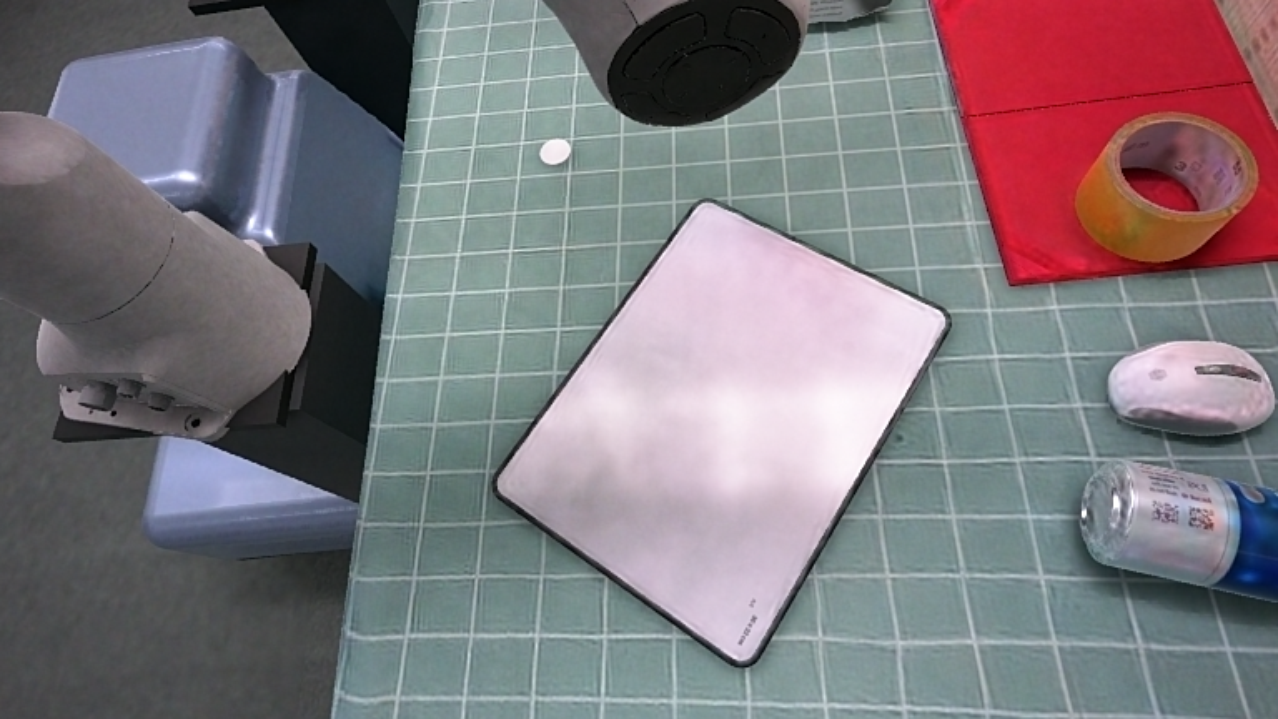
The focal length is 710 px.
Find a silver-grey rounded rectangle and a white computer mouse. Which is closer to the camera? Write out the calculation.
Silver-grey rounded rectangle: pixel (739, 366), depth ≈ 53.6 cm
White computer mouse: pixel (1147, 381), depth ≈ 46.7 cm
Comparison: 46.7 < 53.6
Closer: white computer mouse
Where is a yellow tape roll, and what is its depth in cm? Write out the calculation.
Pixel: (1109, 212)
Edge pixels: (1113, 135), (1212, 235)
Span in the image = √((1212 − 1113)² + (235 − 135)²) = 141 px
True span ≈ 9.6 cm
Distance from the camera = focal length × true span / span in the image = 710 × 9.6 / 141 = 48.3 cm
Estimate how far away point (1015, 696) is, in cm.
43.3
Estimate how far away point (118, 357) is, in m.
0.50
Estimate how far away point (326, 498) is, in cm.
102.3
